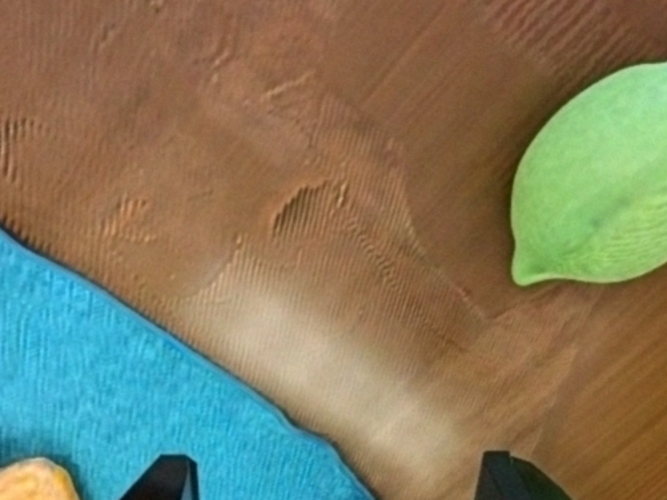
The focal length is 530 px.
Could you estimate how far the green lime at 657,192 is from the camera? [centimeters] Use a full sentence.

Relative to the camera, the green lime at 657,192 sits at a depth of 11.3 centimeters.

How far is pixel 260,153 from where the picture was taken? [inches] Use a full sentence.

The range from the camera to pixel 260,153 is 5.9 inches.

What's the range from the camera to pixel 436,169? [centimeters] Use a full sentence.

The distance between the lens and pixel 436,169 is 15.3 centimeters.

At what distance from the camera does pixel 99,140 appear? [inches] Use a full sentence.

The camera sees pixel 99,140 at a depth of 5.8 inches.

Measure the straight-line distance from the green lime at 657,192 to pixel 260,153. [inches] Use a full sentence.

Measured in 3D, the distance from the green lime at 657,192 to pixel 260,153 is 3.8 inches.

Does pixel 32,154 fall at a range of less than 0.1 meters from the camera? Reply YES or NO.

NO

